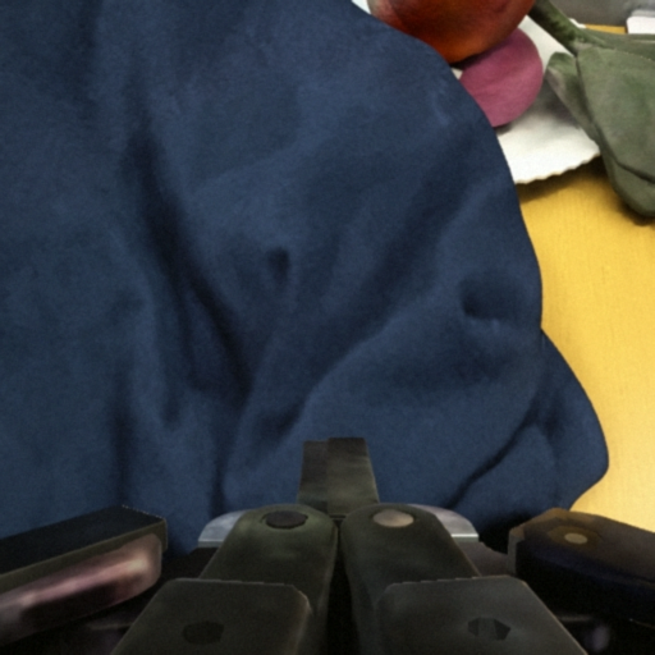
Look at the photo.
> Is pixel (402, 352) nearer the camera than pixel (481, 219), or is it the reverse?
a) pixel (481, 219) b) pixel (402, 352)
b
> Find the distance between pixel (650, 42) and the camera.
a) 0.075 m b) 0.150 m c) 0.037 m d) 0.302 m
d
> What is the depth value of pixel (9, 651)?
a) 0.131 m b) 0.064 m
b
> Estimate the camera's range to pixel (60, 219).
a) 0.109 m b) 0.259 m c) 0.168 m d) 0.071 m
c
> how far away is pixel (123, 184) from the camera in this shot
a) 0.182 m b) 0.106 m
a
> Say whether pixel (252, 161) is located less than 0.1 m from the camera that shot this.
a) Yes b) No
b
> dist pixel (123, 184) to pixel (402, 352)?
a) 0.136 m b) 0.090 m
b
